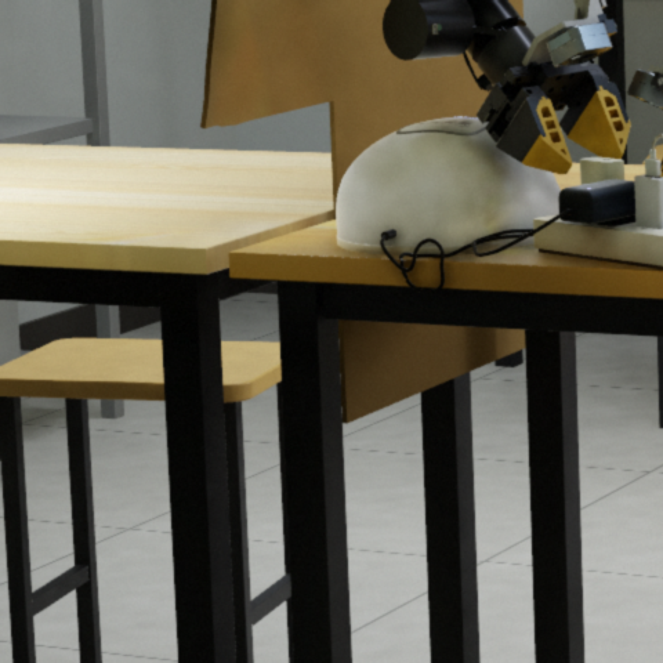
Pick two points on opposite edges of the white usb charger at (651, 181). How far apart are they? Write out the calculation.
True size: about 6.7 cm
Endpoints: (650, 149), (653, 229)
Size in pixels = sqrt((653 - 650)^2 + (229 - 149)^2) = 80 px
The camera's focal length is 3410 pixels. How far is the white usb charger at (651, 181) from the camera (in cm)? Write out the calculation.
Distance = focal length * true size / size in pixels = 3410 * 6.7 / 80 = 285.6 cm
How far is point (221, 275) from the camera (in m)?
3.120
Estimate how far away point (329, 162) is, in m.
3.551
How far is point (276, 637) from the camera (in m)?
4.542
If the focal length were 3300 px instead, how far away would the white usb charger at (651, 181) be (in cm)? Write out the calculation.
Distance = focal length * true size / size in pixels = 3300 * 6.7 / 80 = 276.4 cm
